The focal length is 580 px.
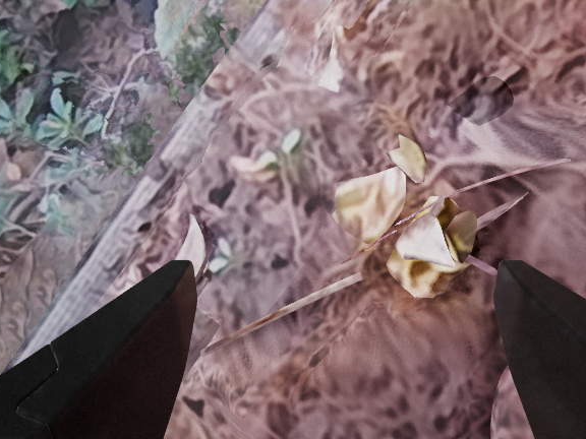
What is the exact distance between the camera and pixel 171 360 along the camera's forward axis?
0.101 m

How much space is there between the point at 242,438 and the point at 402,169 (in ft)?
0.444

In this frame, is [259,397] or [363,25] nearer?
[259,397]

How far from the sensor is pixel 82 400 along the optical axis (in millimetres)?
73

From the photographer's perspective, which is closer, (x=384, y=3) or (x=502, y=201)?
(x=502, y=201)

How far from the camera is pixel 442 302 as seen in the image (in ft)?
0.708

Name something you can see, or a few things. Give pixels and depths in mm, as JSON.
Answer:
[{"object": "dry twig", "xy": [285, 311], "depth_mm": 249}, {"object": "dried arched leaf", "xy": [340, 48], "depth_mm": 278}, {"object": "dried cream leaf", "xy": [368, 217], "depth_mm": 250}]

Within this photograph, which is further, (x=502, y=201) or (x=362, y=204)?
(x=362, y=204)

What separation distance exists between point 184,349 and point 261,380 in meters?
0.127

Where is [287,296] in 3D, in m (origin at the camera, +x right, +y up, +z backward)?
(-0.002, -0.035, -0.263)

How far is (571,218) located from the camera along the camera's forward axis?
0.617 ft

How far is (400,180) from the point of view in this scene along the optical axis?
9.75 inches

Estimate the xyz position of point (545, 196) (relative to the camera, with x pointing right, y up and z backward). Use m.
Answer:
(0.088, 0.008, -0.196)

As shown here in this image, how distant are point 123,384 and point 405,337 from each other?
14.0cm

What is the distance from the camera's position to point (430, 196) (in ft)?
0.781

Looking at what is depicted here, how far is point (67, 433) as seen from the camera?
70mm

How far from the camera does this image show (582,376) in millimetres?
80

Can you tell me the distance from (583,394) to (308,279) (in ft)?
0.604
